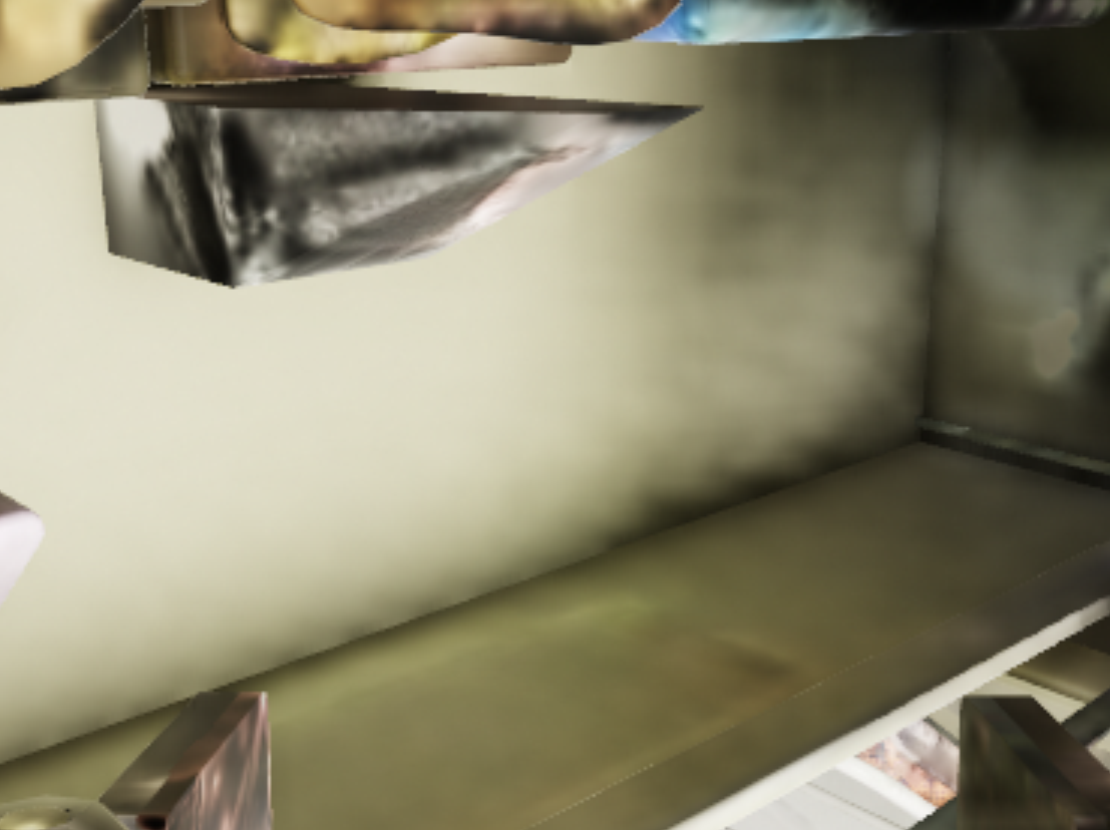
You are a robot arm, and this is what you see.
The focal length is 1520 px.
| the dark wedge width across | 1.8 inches |
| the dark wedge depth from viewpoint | 14.5 inches |
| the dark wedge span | 5.4 inches |
